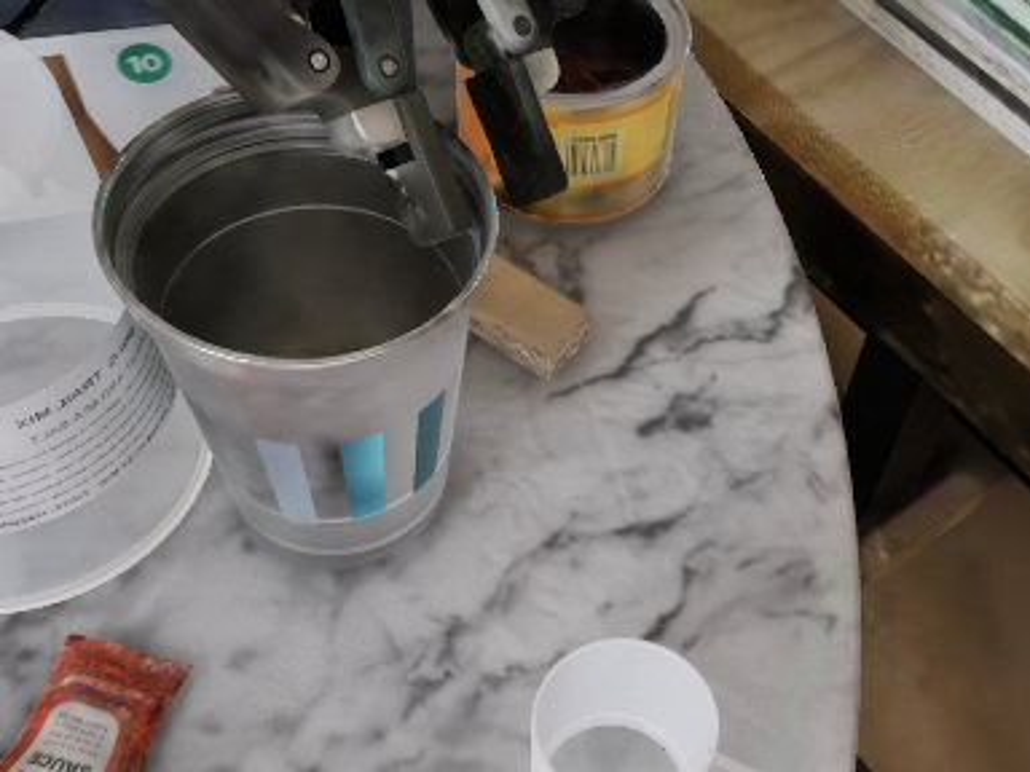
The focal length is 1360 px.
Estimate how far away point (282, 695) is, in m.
0.392
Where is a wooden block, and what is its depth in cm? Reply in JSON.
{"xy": [502, 317], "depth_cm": 46.5}
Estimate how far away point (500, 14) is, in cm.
35.7
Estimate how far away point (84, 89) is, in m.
0.440
